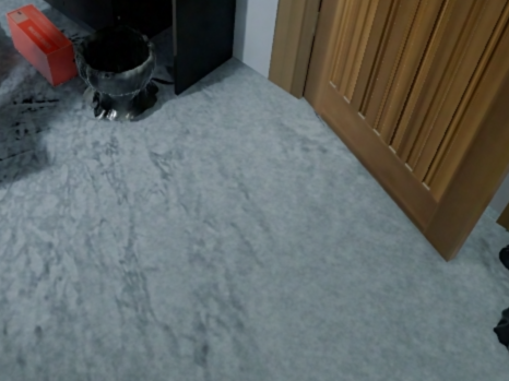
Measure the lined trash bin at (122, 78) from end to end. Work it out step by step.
Real span ≈ 35.2 cm
Opposite edges: (110, 26), (127, 121)
Span in the image = √((127 - 110)² + (121 - 26)²) = 97 px
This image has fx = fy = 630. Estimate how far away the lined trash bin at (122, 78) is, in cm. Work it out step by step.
Distance from the camera = focal length × real span / span in the image = 630 × 35.2 / 97 = 228.6 cm
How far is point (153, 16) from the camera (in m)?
2.605
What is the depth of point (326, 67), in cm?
231.8
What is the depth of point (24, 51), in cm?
247.5
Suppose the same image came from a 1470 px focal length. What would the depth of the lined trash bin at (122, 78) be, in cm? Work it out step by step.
Distance from the camera = focal length × real span / span in the image = 1470 × 35.2 / 97 = 533.4 cm
